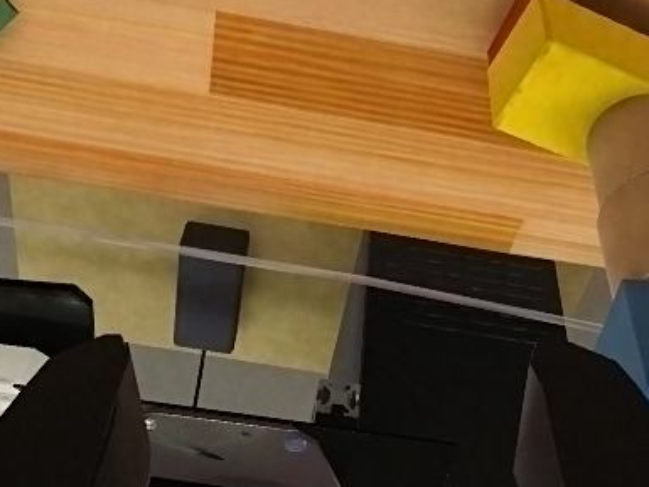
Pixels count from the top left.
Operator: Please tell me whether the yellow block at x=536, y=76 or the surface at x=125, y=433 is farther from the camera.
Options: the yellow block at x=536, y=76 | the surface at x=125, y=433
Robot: the yellow block at x=536, y=76
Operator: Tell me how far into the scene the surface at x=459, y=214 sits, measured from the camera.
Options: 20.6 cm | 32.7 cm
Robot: 32.7 cm
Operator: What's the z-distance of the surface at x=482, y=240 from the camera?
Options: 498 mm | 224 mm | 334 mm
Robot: 334 mm
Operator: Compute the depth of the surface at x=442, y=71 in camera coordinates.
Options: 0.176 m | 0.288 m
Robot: 0.288 m
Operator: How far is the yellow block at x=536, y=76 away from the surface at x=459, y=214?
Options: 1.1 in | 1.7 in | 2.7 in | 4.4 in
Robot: 4.4 in
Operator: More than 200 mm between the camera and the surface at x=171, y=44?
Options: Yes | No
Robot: Yes
